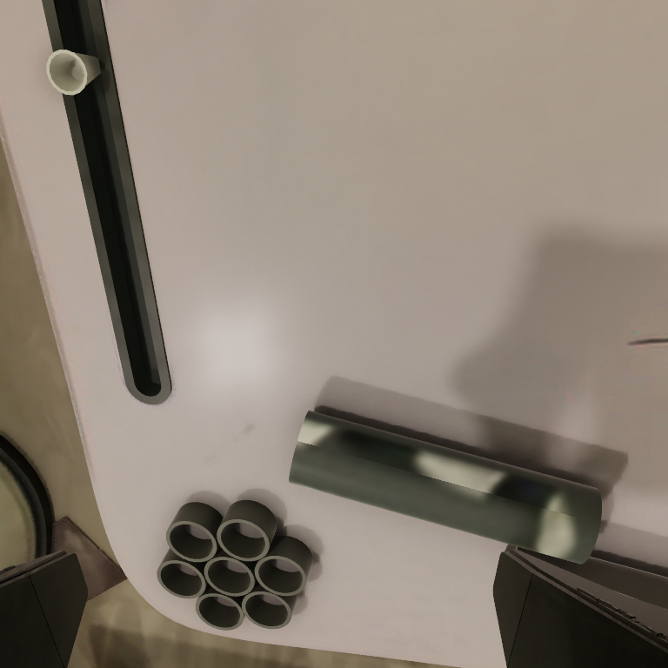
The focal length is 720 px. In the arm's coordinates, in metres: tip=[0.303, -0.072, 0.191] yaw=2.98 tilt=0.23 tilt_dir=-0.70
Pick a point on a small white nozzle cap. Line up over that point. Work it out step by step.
Small white nozzle cap: at (73, 75)
Going straight down, the gripper lands at: (399, 225)
Error right in the picture: about -0.124 m
Error up in the picture: about 0.052 m
Picture right, in the arm's axes = (cos(yaw), sin(yaw)) = (cos(2.98), sin(2.98)) = (-0.987, 0.161)
Picture up, in the arm's axes = (-sin(yaw), cos(yaw)) = (-0.161, -0.987)
Move = error right * picture right + error up * picture up = -0.124 * (-0.987, 0.161) + 0.052 * (-0.161, -0.987) = (0.114, -0.071) m
Target = tip + move = (0.303, -0.072) + (0.114, -0.071) = (0.417, -0.143) m
Length of the move = sqrt(0.114^2 + (-0.071)^2) = 0.134 m
Lined up already (within 0.02 m)? 0.134 >= 0.02, so no
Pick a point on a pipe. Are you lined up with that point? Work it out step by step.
Pipe: at (470, 484)
Going straight down, the gripper lands at: (399, 225)
Error right in the picture: about 0.035 m
Error up in the picture: about -0.098 m
Picture right, in the arm's axes = (cos(yaw), sin(yaw)) = (cos(2.98), sin(2.98)) = (-0.987, 0.161)
Picture up, in the arm's axes = (-sin(yaw), cos(yaw)) = (-0.161, -0.987)
Move = error right * picture right + error up * picture up = 0.035 * (-0.987, 0.161) + (-0.098) * (-0.161, -0.987) = (-0.019, 0.102) m
Target = tip + move = (0.303, -0.072) + (-0.019, 0.102) = (0.284, 0.030) m
Length of the move = sqrt((-0.019)^2 + 0.102^2) = 0.104 m
Lined up (within 0.02 m)? 0.104 >= 0.02, so no
